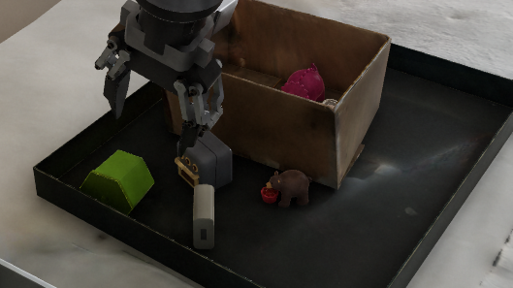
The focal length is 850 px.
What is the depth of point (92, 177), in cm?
76.8
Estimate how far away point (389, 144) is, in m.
0.856
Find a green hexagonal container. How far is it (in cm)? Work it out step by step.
Location: (129, 164)
Endpoints: (110, 157), (147, 191)
Span in the image = √((147 - 110)² + (191 - 157)²) = 50 px
Physical span ≈ 4.6 cm
Depth = focal length · physical span / span in the image = 850 · 4.6 / 50 = 78.2 cm
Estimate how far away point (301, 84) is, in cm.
88.3
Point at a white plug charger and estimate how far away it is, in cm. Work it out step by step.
Location: (203, 203)
Endpoints: (203, 184), (203, 248)
Span in the image = 248 - 184 = 64 px
Physical span ≈ 5.7 cm
Depth = focal length · physical span / span in the image = 850 · 5.7 / 64 = 75.7 cm
